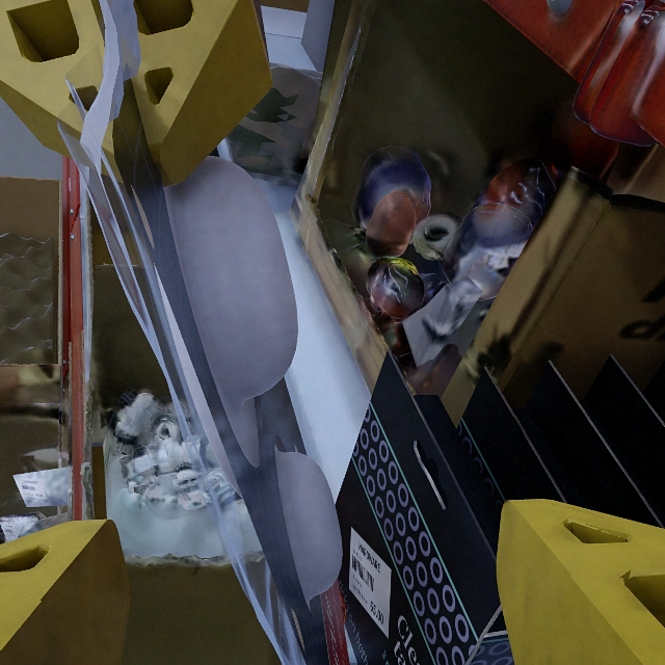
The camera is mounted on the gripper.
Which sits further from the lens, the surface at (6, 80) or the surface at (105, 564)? the surface at (6, 80)
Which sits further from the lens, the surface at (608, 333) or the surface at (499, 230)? the surface at (499, 230)
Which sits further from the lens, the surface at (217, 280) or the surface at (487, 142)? the surface at (487, 142)
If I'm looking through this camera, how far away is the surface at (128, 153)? around 4.7 inches
